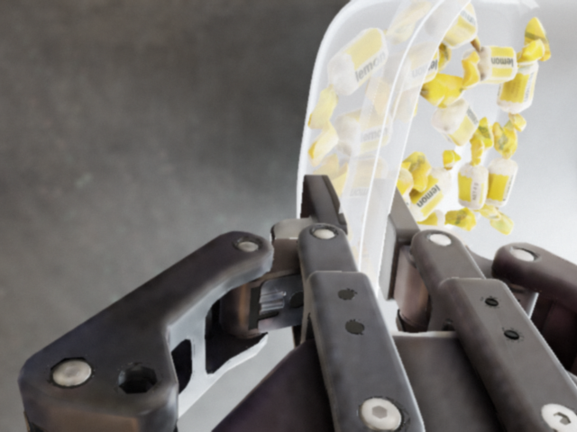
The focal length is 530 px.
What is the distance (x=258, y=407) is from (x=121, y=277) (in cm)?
12.4

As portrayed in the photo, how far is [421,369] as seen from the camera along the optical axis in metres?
0.088

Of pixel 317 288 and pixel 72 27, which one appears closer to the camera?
pixel 317 288

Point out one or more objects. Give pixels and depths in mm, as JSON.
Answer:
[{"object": "sweet", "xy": [506, 147], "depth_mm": 251}]

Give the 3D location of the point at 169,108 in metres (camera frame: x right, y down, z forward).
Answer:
(-0.039, -0.035, 0.173)

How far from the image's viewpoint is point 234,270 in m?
0.107

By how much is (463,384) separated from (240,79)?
0.432 feet

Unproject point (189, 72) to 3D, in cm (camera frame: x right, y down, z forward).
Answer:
(-3.2, -4.7, 17.2)

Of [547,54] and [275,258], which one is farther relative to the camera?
[547,54]

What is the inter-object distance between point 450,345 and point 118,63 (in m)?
0.121

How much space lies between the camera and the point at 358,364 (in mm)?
79

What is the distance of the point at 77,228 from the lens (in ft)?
0.558

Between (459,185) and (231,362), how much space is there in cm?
16.3

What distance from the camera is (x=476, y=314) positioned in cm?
9.3

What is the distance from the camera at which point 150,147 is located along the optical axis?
17.4cm

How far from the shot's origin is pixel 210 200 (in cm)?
19.9

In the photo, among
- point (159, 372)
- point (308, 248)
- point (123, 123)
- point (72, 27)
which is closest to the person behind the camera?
point (159, 372)

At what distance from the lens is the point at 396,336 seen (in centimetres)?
9.6
